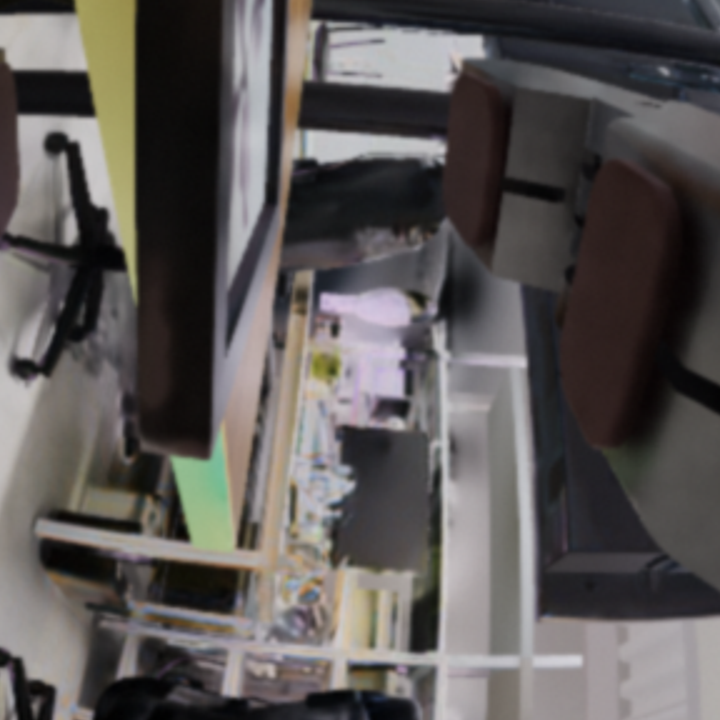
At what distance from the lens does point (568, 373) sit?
0.292ft

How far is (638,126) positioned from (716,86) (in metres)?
1.08

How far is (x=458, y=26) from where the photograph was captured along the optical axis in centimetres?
83.8

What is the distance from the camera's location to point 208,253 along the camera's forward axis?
12.7 cm

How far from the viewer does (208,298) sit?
13.1cm

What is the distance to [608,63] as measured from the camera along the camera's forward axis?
0.97 m

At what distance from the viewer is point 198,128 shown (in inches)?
4.59

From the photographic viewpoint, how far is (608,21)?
83.7 centimetres

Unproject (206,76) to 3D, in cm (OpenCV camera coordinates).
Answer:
(-2.5, -4.7, 11.2)

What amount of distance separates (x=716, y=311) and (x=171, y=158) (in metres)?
0.09

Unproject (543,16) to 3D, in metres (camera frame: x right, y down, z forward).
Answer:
(0.245, -0.414, 0.830)

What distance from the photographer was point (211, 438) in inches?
5.73

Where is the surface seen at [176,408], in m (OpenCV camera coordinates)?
(-0.036, 0.010, 0.142)

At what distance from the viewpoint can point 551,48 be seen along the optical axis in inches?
37.98
